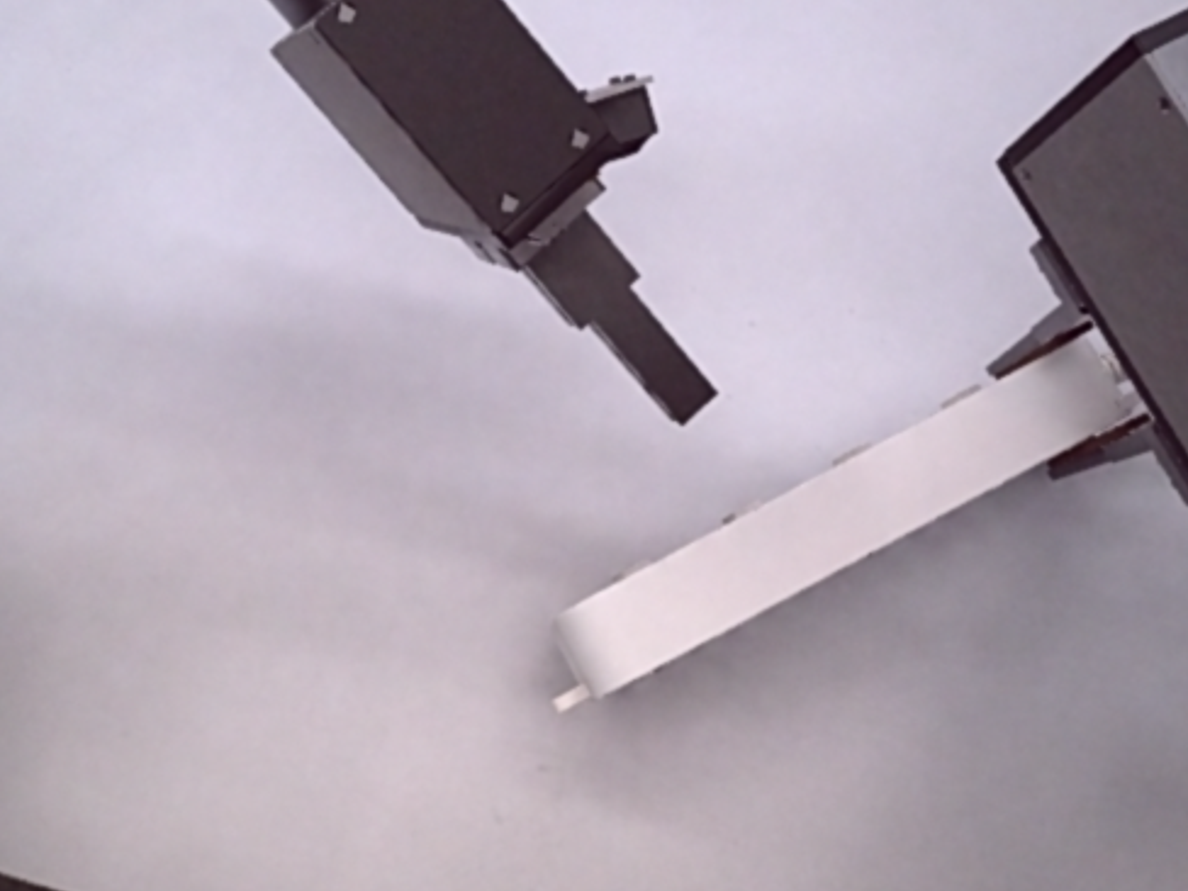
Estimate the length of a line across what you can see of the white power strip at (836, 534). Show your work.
Physical size ≈ 3.0 cm
Endpoints: (808, 480), (853, 564)
Apparent size = √((853 − 808)² + (564 − 480)²) = 95 px
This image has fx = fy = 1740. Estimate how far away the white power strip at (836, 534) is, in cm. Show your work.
Depth = focal length × physical size / apparent size = 1740 × 3.0 / 95 = 54.9 cm
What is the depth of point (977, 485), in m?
0.563
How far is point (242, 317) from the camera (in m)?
0.702
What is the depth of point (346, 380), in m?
0.684
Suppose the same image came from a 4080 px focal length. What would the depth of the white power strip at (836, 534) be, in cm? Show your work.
Depth = focal length × physical size / apparent size = 4080 × 3.0 / 95 = 128.8 cm
